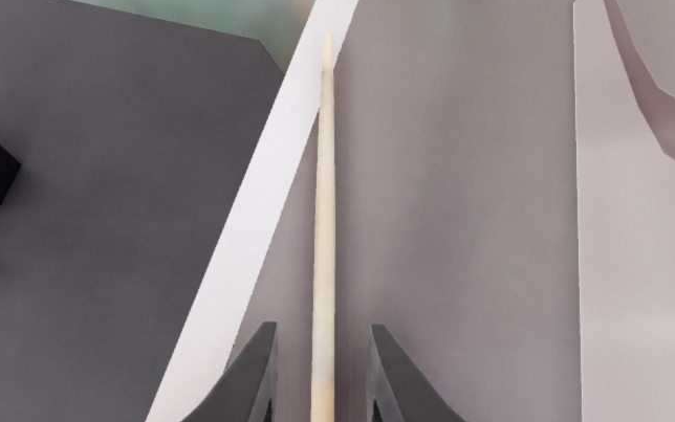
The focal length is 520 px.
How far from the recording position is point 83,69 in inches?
24.26

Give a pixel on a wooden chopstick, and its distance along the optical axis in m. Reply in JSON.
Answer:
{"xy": [323, 393], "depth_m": 0.117}

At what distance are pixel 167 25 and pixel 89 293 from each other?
34.0 centimetres

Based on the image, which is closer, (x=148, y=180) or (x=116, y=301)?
(x=116, y=301)

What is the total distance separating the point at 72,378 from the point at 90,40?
1.301 feet

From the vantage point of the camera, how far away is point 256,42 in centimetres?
64.4

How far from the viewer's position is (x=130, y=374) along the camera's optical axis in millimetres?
488

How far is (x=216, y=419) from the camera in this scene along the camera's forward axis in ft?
0.226

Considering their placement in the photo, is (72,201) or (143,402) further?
(72,201)

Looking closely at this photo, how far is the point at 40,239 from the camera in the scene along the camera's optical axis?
53.4cm

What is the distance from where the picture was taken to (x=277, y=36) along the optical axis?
965 mm

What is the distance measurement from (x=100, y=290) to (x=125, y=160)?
0.146 m

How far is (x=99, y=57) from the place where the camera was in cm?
62.4

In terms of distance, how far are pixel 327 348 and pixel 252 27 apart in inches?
36.96

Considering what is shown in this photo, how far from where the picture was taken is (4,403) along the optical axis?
0.473 m

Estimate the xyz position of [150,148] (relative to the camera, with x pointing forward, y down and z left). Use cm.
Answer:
(58.0, -7.0, 20.9)

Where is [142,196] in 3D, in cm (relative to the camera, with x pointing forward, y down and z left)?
(55.8, -1.6, 20.9)

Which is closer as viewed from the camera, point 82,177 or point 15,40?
point 82,177
